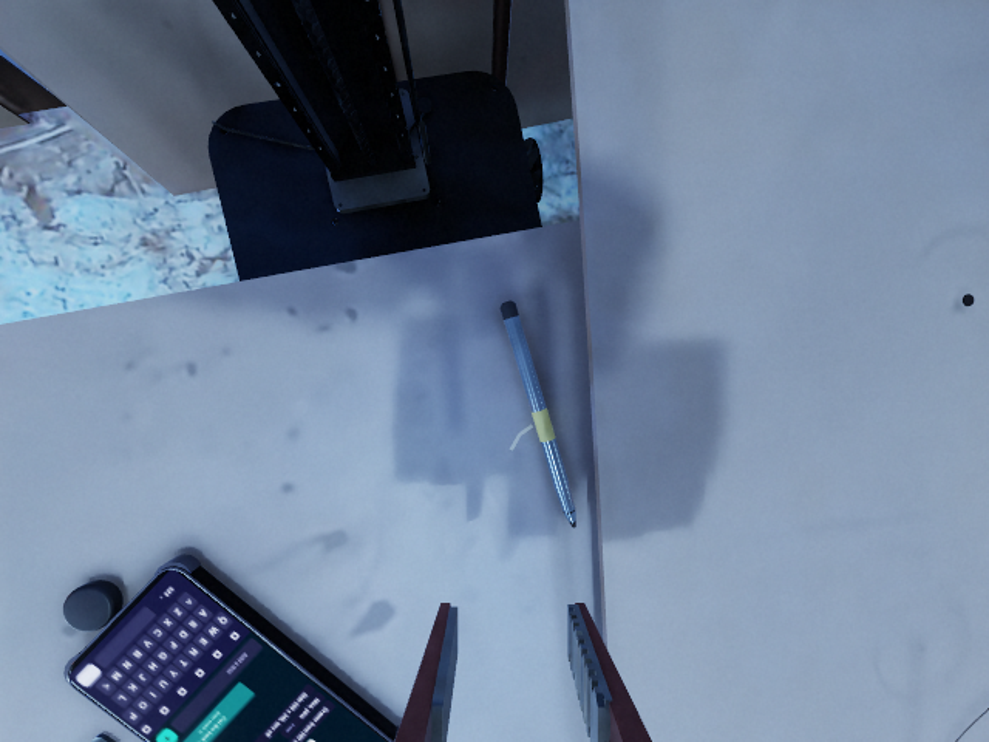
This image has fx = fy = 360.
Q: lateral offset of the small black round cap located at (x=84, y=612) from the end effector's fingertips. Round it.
Left 21 centimeters.
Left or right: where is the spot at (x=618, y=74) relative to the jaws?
Right.
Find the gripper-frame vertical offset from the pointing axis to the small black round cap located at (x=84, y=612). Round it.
Down 2 centimeters.
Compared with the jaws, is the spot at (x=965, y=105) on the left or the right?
Right.
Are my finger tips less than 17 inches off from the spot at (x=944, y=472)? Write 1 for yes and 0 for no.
1
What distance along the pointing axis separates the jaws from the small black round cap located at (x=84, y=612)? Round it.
4 centimeters.
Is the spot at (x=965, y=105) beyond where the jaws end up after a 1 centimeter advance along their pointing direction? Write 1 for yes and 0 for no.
1
